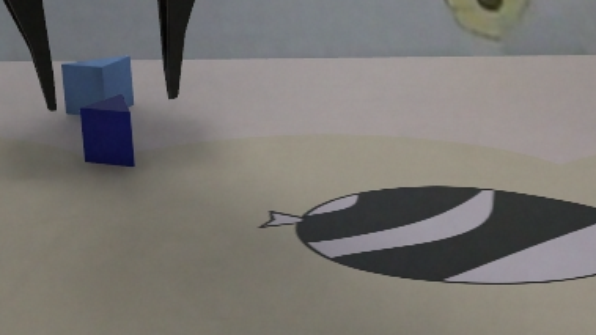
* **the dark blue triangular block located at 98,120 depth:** 81.4 centimetres
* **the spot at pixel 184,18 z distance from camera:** 79.5 centimetres
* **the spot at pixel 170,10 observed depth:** 79.2 centimetres
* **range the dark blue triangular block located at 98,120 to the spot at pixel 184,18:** 6.7 centimetres
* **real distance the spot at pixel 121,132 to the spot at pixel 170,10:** 6.5 centimetres
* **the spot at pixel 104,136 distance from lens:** 81.5 centimetres
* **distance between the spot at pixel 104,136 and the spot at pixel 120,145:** 0.9 centimetres
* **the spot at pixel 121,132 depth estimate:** 81.0 centimetres
